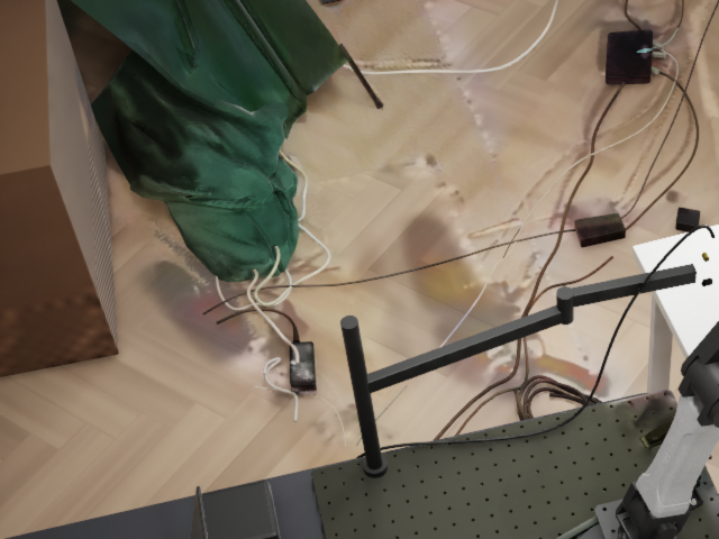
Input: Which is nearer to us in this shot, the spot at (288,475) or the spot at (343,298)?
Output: the spot at (288,475)
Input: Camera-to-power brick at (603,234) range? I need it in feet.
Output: 11.9 ft
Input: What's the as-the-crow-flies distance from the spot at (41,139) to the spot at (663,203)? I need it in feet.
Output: 5.1 ft
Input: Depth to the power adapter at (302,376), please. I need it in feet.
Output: 11.2 ft
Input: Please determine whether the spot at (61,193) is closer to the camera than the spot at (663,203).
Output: yes
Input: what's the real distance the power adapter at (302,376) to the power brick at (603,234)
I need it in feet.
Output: 2.7 ft
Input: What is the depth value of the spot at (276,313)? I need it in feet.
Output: 11.9 ft
